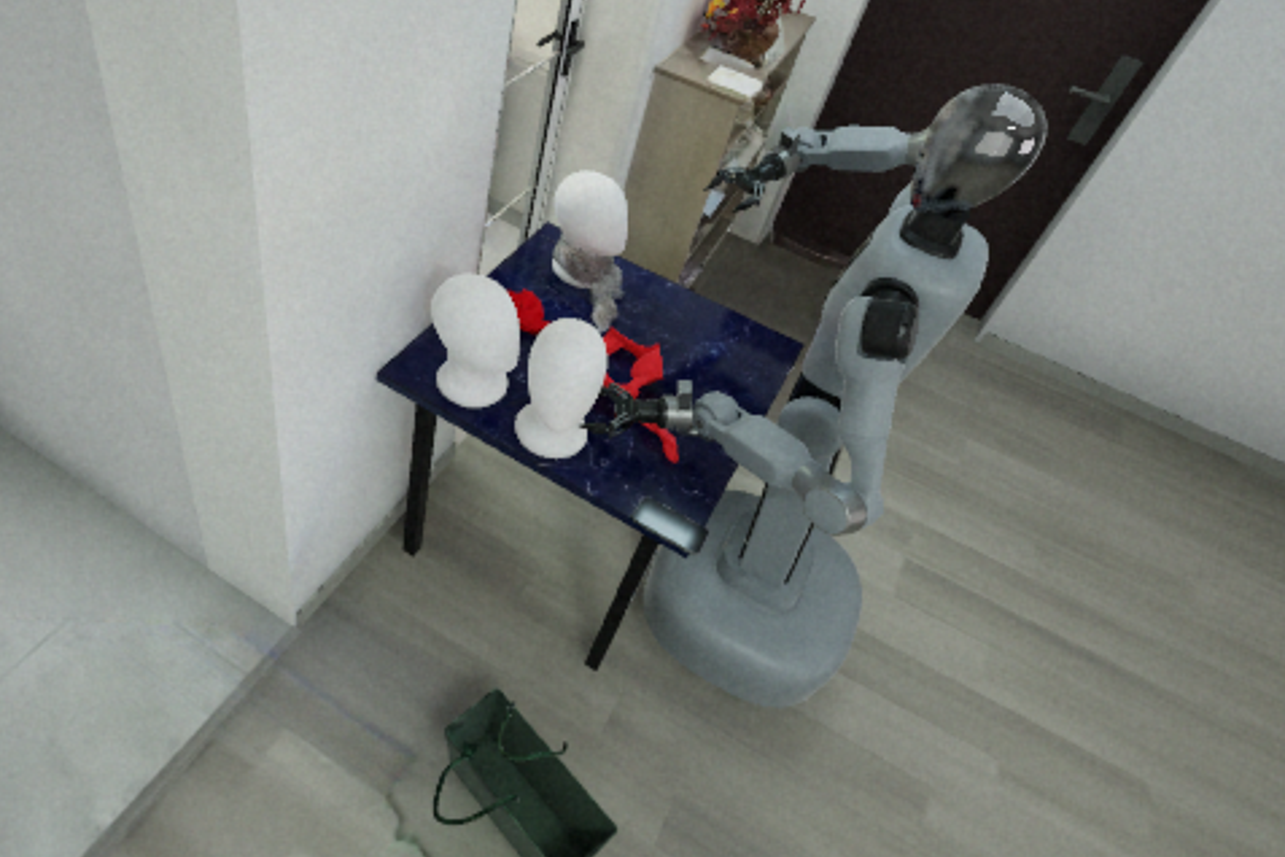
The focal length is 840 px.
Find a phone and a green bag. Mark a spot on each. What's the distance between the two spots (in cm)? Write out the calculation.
Phone: pixel (666, 524), depth ≈ 176.5 cm
Green bag: pixel (483, 755), depth ≈ 213.6 cm
Offset in the image plane ≈ 75.9 cm
Depth offset = 213.6 − 176.5 = 37.1 cm
Total distance = √(offset in the image plane² + depth offset²) = √(75.9² + 37.1²) = 84.5 cm
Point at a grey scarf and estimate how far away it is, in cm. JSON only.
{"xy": [588, 270], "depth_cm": 222.9}
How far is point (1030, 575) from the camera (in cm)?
280.9
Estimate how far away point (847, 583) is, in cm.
234.4
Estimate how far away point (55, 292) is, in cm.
187.8
